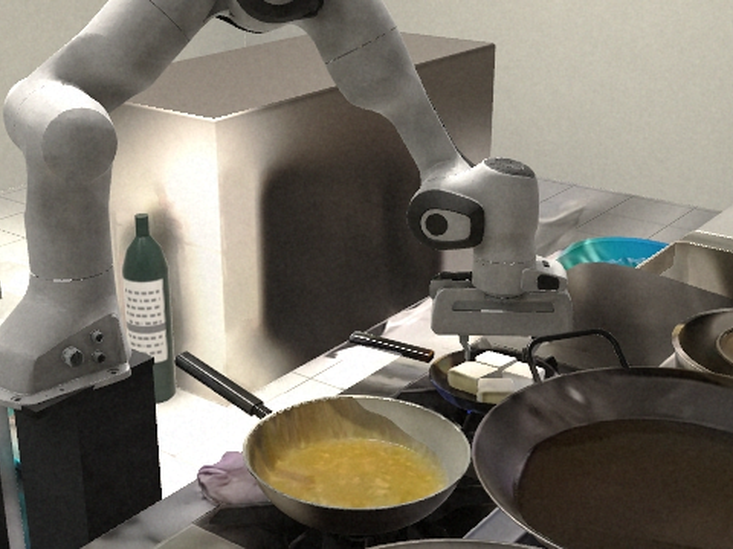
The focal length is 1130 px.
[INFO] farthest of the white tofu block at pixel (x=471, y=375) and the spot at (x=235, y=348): the spot at (x=235, y=348)
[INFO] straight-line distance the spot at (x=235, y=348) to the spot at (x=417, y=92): 6 ft
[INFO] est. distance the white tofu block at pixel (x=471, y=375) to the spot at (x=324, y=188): 6 ft
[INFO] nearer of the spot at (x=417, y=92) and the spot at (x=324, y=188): the spot at (x=417, y=92)
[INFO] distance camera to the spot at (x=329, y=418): 5 ft
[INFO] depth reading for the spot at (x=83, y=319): 5 ft
